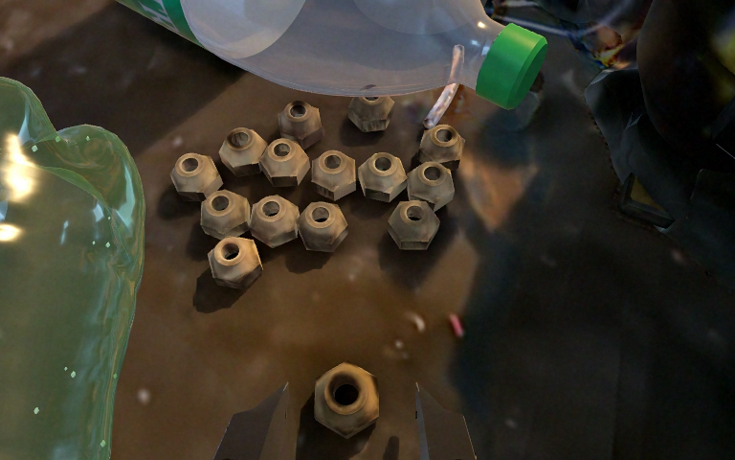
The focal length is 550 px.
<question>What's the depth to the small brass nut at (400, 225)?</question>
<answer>About 237 millimeters.</answer>
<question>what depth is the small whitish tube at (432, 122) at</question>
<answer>About 273 millimeters.</answer>
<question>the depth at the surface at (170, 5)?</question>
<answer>About 238 millimeters.</answer>
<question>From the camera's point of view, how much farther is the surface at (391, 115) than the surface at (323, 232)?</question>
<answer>About 45 millimeters.</answer>
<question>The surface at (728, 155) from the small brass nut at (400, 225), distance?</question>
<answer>About 129 millimeters.</answer>
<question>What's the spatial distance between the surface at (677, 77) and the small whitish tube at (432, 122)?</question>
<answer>About 107 millimeters.</answer>
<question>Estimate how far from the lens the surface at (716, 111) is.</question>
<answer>About 202 millimeters.</answer>
